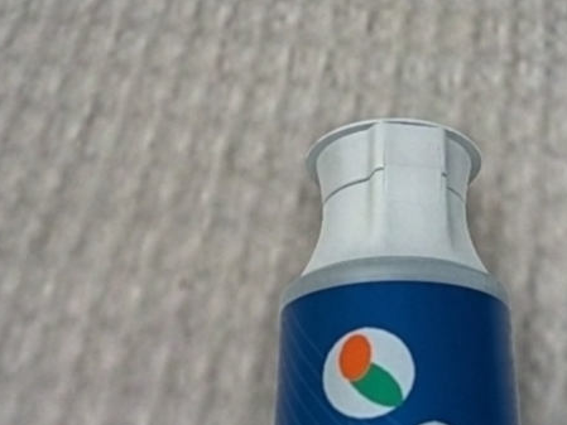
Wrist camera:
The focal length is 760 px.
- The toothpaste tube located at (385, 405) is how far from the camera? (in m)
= 0.097
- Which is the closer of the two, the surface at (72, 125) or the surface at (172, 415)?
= surface at (172, 415)
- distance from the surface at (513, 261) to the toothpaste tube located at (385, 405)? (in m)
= 0.055
